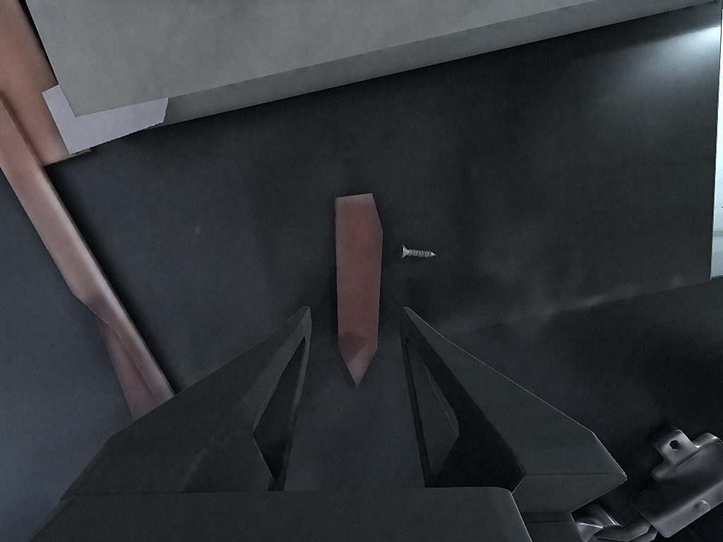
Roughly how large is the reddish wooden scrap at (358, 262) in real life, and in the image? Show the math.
Physical span ≈ 10.5 cm
Opposite edges: (357, 194), (362, 377)
Span in the image = √((362 − 357)² + (377 − 194)²) = 183 px
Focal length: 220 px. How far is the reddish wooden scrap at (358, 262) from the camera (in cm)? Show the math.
Depth = focal length × physical span / span in the image = 220 × 10.5 / 183 = 12.6 cm
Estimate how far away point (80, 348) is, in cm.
13.2
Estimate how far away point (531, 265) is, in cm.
12.7
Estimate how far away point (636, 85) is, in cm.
11.2
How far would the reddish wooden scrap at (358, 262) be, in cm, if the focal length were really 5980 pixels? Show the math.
Depth = focal length × physical span / span in the image = 5980 × 10.5 / 183 = 343.1 cm
